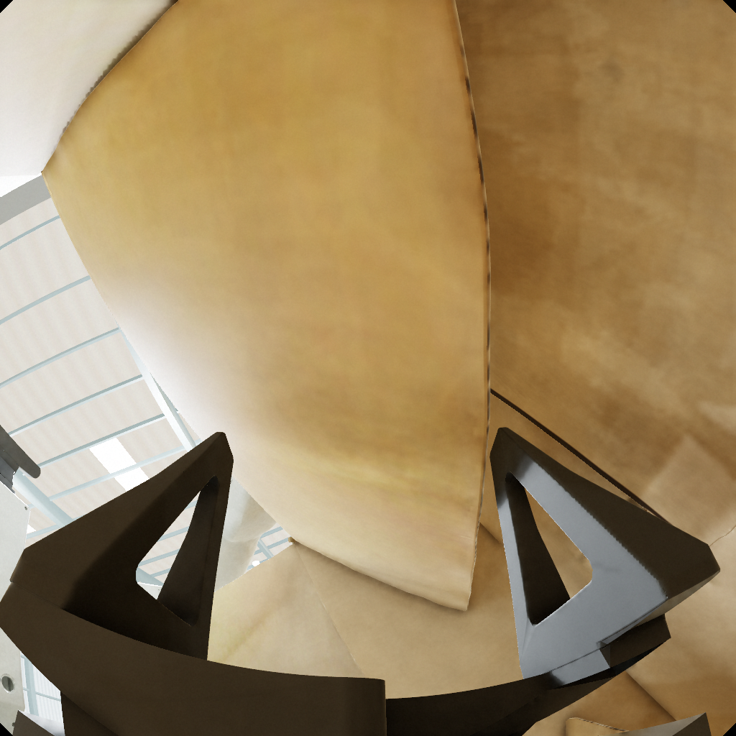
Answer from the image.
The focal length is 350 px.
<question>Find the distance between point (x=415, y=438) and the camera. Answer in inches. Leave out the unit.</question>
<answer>3.8</answer>
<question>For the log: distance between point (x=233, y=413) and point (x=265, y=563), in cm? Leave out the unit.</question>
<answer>25.1</answer>
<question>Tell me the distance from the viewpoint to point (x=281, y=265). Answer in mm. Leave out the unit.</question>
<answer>76</answer>
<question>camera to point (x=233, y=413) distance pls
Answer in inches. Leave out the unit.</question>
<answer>5.8</answer>
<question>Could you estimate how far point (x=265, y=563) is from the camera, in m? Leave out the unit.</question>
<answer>0.315</answer>
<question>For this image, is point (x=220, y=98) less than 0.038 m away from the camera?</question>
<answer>No</answer>
